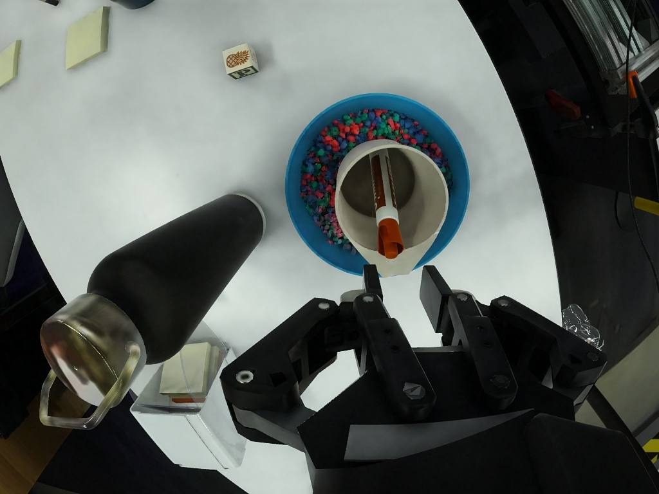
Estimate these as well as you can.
> What is the depth value of the blue bowl at [316, 237], in millimetres? Return JSON.
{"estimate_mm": 303}
> Give me the depth of the spot at pixel [313, 32]. Give it in millimetres. Return JSON.
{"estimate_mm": 283}
> Give the depth of the black water bottle at [166, 285] relative to the camera. Give it in millimetres. Return JSON.
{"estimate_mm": 143}
> dist the spot at pixel [78, 29] to the black water bottle at [166, 285], in millimetres? Return JSON.
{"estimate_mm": 451}
> What is the depth value of the spot at pixel [508, 98], in millimetres? Return JSON.
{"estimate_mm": 298}
> If I'm looking through this camera, how far away is the marker at [383, 182], in millimetres? Return JSON.
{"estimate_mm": 238}
> Estimate depth: the spot at pixel [594, 133]. Give it in millimetres. Return JSON.
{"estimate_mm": 375}
